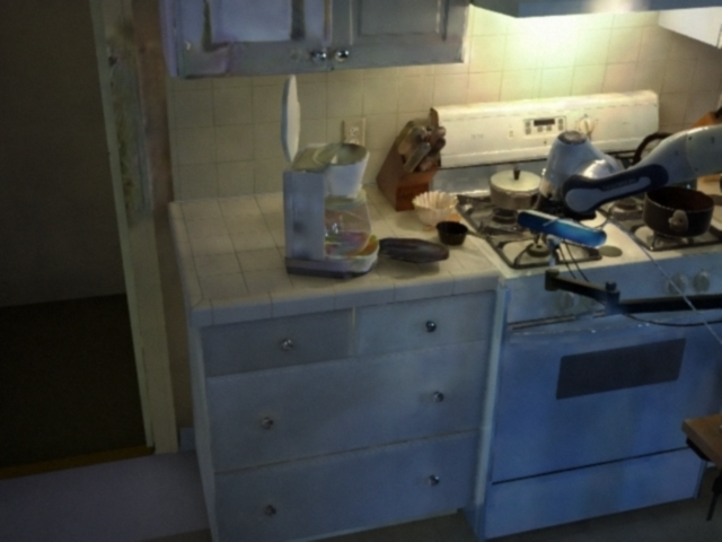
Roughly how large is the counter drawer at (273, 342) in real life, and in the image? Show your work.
True size ≈ 37.5 cm
Edge pixels: (203, 352), (352, 332)
Size in the image = √((352 − 203)² + (352 − 332)²) = 150 px
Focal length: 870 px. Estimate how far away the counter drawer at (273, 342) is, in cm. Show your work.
Depth = focal length × true size / size in the image = 870 × 37.5 / 150 = 217.5 cm
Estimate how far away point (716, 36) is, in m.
2.480
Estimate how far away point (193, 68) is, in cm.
208.5
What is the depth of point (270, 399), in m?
2.229
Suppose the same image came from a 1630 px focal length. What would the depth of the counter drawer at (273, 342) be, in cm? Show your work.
Depth = focal length × true size / size in the image = 1630 × 37.5 / 150 = 407.5 cm
